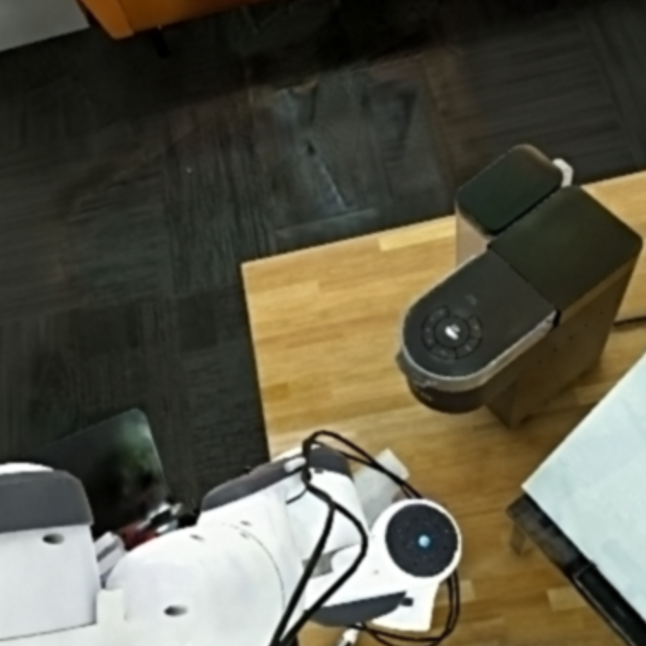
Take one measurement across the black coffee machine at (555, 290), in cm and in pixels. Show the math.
Real span ≈ 31.1 cm
Endpoints: (418, 399), (633, 229)
Apparent span = √((633 − 418)² + (399 − 229)²) = 274 px
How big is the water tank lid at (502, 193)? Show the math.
Real span ≈ 12.3 cm
Endpoints: (468, 219), (548, 159)
Apparent span = √((548 − 468)² + (219 − 159)²) = 100 px
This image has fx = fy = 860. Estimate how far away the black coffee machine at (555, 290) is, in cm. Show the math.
Depth = focal length × real span ÷ apparent span = 860 × 31.1 ÷ 274 = 97.6 cm
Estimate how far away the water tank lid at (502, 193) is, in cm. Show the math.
Depth = focal length × real span ÷ apparent span = 860 × 12.3 ÷ 100 = 105.8 cm
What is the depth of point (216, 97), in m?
2.576
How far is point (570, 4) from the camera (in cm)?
244.0
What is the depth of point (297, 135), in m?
2.450
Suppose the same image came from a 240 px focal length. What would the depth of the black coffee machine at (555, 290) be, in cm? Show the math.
Depth = focal length × real span ÷ apparent span = 240 × 31.1 ÷ 274 = 27.2 cm
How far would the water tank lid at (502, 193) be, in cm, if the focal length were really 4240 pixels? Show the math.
Depth = focal length × real span ÷ apparent span = 4240 × 12.3 ÷ 100 = 521.5 cm
